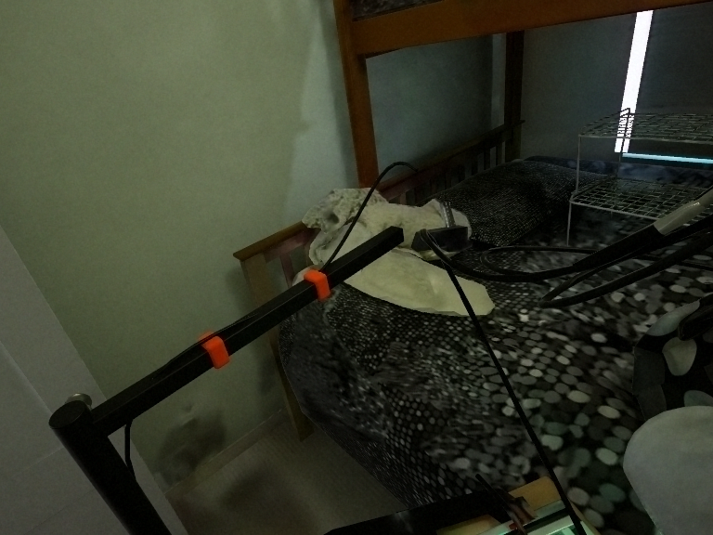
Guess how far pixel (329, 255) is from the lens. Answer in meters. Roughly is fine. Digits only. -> 1.4
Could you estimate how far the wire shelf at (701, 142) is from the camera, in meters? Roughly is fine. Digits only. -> 1.0
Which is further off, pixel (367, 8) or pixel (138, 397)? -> pixel (367, 8)
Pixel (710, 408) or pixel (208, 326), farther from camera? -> pixel (208, 326)
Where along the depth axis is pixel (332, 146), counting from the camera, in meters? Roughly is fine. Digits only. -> 1.6
